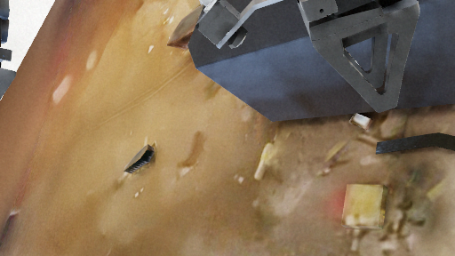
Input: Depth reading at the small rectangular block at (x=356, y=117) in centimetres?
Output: 78.1
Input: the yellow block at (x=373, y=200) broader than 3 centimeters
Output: Yes
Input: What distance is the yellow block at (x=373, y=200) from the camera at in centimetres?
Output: 67.5
